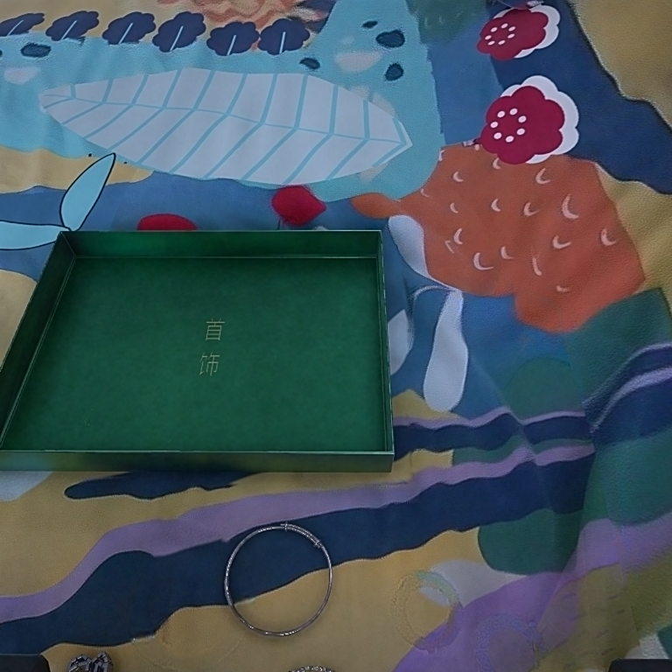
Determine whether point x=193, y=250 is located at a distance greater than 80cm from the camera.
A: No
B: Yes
A
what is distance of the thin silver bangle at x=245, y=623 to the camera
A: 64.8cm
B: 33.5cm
B
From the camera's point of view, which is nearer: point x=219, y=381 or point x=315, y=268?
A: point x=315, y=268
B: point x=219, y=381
B
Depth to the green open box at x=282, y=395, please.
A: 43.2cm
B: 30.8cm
A
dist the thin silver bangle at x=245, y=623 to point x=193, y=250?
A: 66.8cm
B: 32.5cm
B
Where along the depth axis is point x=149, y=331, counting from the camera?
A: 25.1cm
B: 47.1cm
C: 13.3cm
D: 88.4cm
B
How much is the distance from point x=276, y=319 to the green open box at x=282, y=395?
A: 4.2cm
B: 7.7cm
B
